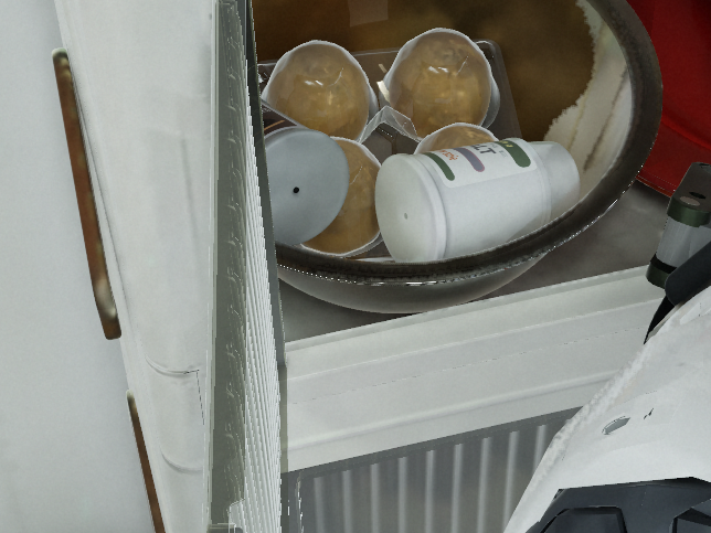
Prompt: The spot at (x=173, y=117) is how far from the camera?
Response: 22.5 in

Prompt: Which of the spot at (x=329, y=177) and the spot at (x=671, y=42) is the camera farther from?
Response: the spot at (x=671, y=42)

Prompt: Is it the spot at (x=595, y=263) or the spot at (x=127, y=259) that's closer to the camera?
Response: the spot at (x=127, y=259)

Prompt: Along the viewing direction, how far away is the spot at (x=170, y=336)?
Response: 25.8 in

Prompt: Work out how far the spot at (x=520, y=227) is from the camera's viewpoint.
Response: 27.6 in

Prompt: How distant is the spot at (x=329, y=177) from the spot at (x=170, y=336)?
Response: 3.6 in

